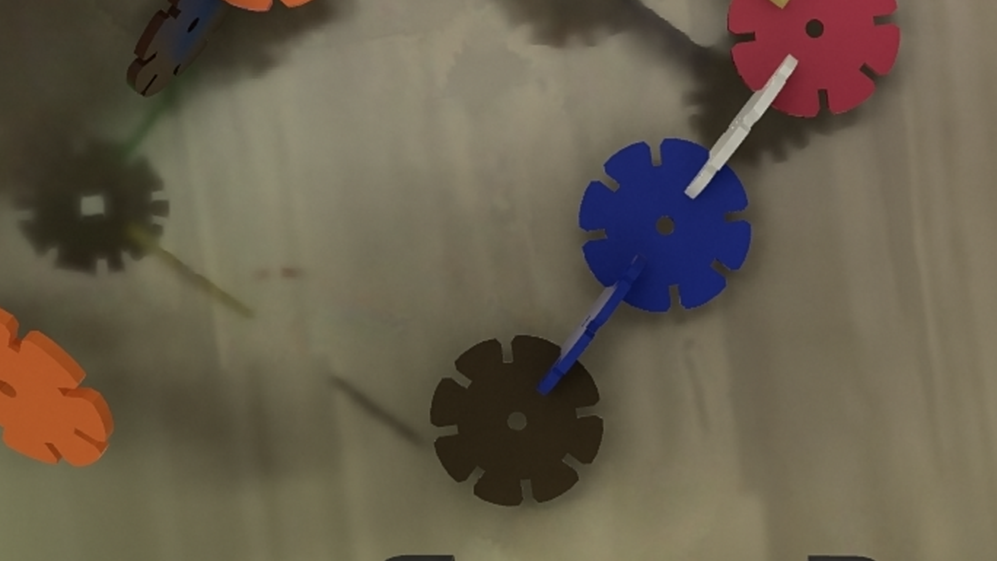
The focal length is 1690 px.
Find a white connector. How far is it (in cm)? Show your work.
Location: (698, 182)
Edge pixels: (689, 195), (792, 57)
Span in pixels = √((792 - 689)² + (195 - 57)²) = 172 px
Actual span ≈ 3.1 cm
Distance = focal length × actual span / span in pixels = 1690 × 3.1 / 172 = 30.5 cm
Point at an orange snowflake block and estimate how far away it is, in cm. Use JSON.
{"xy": [80, 420], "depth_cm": 24.2}
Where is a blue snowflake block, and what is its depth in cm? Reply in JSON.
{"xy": [656, 191], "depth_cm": 31.5}
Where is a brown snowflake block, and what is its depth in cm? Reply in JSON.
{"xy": [470, 407], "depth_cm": 31.6}
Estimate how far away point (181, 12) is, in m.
0.297
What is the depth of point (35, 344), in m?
0.231
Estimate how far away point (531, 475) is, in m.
0.318
